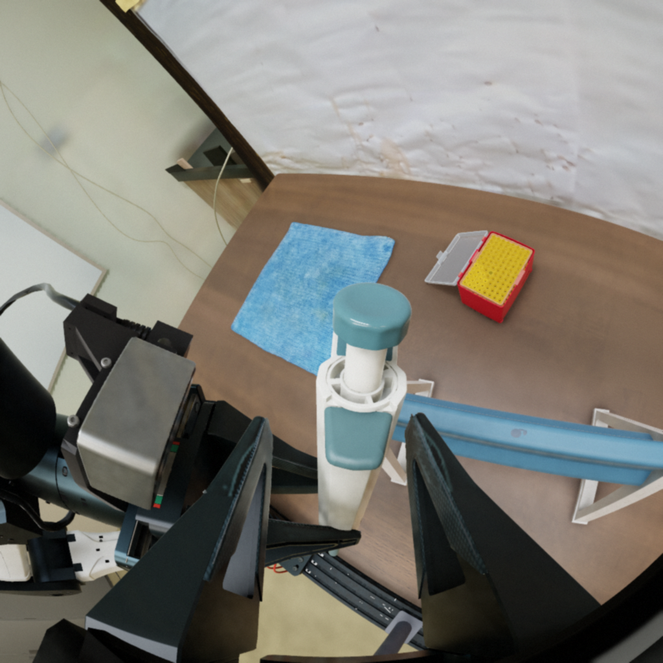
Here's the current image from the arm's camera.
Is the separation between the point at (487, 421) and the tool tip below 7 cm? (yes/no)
no
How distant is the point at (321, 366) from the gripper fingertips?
I'd put it at 2.5 cm.
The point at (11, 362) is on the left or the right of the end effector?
I'd say left.
